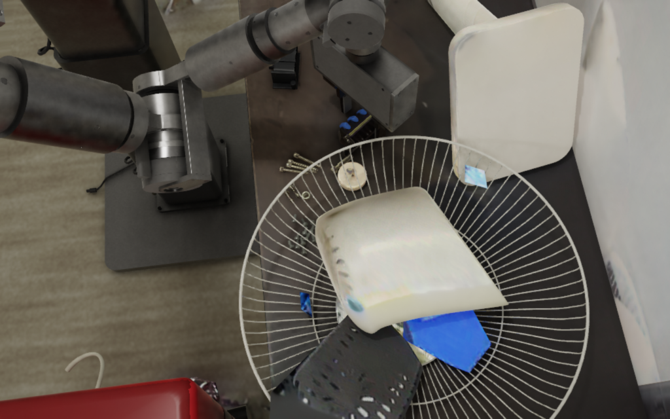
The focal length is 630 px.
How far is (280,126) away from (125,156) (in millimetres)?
971

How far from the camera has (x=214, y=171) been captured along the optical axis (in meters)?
1.618

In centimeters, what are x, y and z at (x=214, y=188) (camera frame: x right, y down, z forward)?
(-31.3, -5.6, 164.7)

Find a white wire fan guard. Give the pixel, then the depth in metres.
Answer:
[586,297], 0.754 metres

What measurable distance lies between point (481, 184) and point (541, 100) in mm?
135

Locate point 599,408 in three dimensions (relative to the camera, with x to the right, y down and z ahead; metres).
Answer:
(0.335, 0.251, 0.799)

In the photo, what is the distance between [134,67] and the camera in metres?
1.091

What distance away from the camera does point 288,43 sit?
2.228 ft

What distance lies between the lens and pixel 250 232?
1.688 m

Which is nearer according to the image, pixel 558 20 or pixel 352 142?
pixel 558 20

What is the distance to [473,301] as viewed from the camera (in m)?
0.769

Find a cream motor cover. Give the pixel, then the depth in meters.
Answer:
[401,241], 0.776 meters

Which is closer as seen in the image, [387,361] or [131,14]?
[387,361]

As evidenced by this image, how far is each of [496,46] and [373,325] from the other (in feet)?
1.214

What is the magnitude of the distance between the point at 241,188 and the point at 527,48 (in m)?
1.082

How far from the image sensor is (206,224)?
1.697 meters

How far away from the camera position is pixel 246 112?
181.0 cm

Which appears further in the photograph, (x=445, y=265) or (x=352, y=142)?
(x=352, y=142)

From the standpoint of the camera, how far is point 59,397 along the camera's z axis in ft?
2.884
